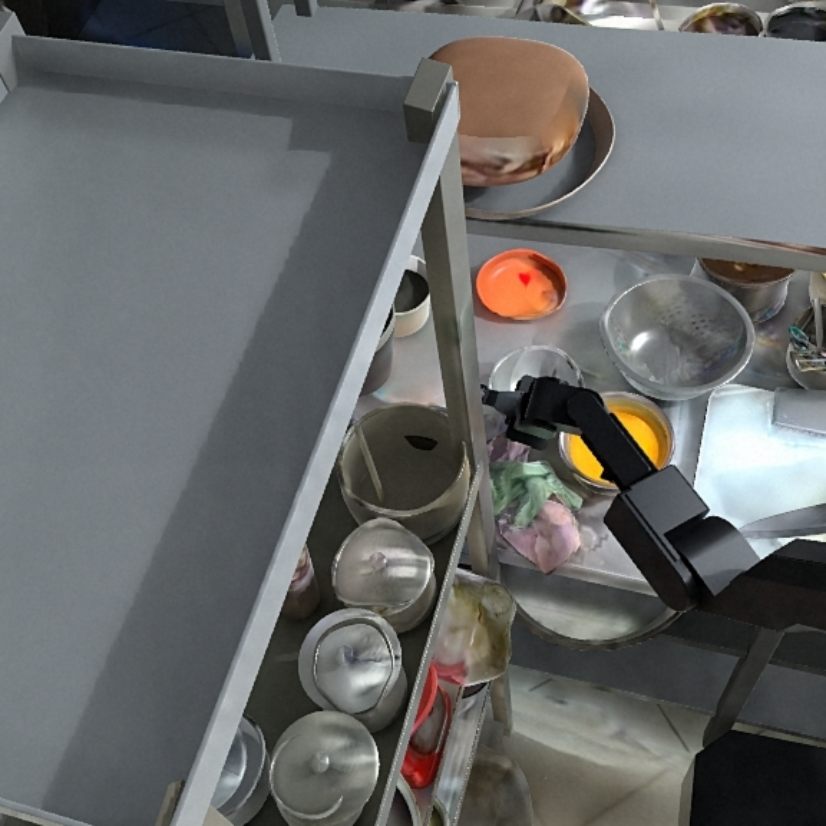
How wide is the metal container at <382, 549>, so I know how far to open the claw?
=> About 0.13 m.
Can you tell how far the perforated metal bowl at <691, 346> is from the camera?
=> About 1.74 m.
